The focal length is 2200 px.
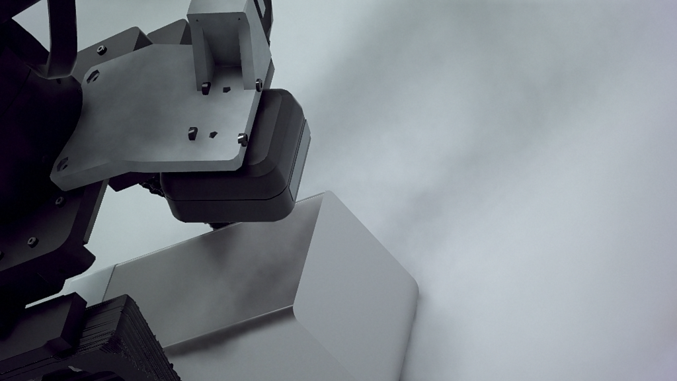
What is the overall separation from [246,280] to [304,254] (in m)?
0.025

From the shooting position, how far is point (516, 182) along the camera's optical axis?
812 mm

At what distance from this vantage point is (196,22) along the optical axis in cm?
69.6

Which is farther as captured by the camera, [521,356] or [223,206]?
[521,356]

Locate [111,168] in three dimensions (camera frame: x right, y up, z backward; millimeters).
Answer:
(-72, 7, -694)

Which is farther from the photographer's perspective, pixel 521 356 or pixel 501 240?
pixel 501 240

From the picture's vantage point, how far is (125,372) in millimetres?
717

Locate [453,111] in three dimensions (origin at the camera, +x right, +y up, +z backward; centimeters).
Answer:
(4.5, 3.1, -86.9)

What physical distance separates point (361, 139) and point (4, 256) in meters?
0.220

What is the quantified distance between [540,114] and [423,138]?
0.058 metres

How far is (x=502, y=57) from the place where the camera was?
0.873m

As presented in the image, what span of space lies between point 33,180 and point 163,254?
10.5 centimetres

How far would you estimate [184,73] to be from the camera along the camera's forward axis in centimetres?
71.1

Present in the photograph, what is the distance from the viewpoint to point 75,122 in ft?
2.371

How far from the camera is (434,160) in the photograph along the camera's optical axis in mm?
855

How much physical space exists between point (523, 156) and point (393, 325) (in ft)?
0.285

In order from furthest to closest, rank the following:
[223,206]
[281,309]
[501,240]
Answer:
[501,240]
[281,309]
[223,206]

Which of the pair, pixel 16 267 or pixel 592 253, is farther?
pixel 592 253

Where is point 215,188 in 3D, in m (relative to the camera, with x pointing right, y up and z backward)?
(-0.039, 0.001, -0.692)

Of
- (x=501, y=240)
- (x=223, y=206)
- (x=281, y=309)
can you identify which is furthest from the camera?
(x=501, y=240)

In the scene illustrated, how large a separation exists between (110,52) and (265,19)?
0.191ft

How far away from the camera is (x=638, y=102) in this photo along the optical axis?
79.9 cm

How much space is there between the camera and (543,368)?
0.735 meters
